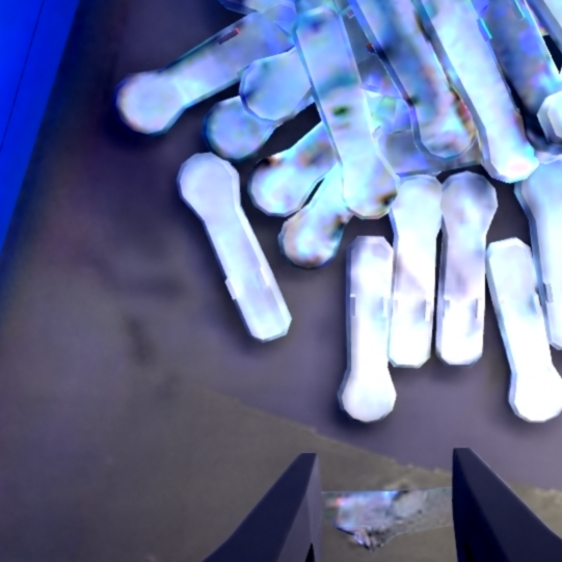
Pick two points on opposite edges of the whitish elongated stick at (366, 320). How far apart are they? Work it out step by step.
True span ≈ 4.1 cm
Opposite edges: (366, 235), (366, 423)
Span in the image = 423 − 235 = 188 px
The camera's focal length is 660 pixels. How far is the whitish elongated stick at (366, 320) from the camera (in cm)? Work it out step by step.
Distance = focal length × true span / span in the image = 660 × 4.1 / 188 = 14.4 cm
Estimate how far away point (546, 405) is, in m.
0.14
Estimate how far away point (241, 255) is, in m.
0.13
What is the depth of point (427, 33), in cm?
11.7
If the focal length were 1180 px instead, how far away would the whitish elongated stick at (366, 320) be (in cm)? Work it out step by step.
Distance = focal length × true span / span in the image = 1180 × 4.1 / 188 = 25.7 cm
